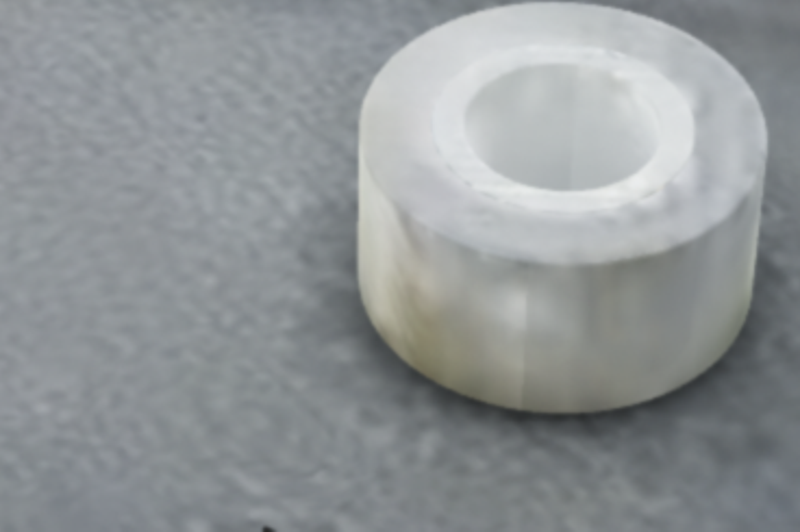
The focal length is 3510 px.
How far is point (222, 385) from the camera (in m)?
0.463
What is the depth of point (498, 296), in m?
0.446
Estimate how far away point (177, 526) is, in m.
0.443
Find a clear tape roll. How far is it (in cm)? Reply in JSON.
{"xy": [490, 239], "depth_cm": 44.4}
